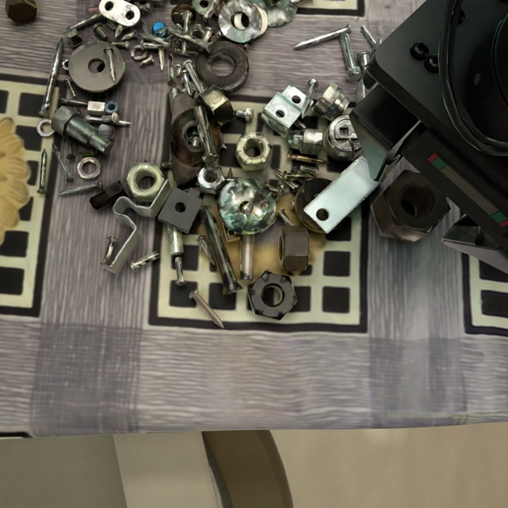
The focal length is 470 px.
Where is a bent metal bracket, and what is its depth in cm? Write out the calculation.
Location: (274, 122)
Edges: (271, 99), (297, 118)
Apparent span = √((297 - 271)² + (118 - 99)²) = 32 px
True span ≈ 1.8 cm
Depth = focal length · true span / apparent span = 470 · 1.8 / 32 = 26.4 cm
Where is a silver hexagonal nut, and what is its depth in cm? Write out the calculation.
Location: (212, 172)
Edges: (206, 164), (216, 194)
Apparent span = √((216 - 206)² + (194 - 164)²) = 32 px
True span ≈ 1.7 cm
Depth = focal length · true span / apparent span = 470 · 1.7 / 32 = 25.0 cm
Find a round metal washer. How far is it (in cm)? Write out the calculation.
Location: (229, 214)
Edges: (217, 205), (275, 205)
Apparent span = 275 - 217 = 58 px
True span ≈ 3.1 cm
Depth = focal length · true span / apparent span = 470 · 3.1 / 58 = 25.1 cm
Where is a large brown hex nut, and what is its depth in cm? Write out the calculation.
Location: (424, 207)
Edges: (384, 189), (430, 231)
Apparent span = √((430 - 384)² + (231 - 189)²) = 62 px
True span ≈ 3.2 cm
Depth = focal length · true span / apparent span = 470 · 3.2 / 62 = 24.3 cm
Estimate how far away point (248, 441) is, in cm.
32.3
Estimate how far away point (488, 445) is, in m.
0.909
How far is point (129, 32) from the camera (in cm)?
28.0
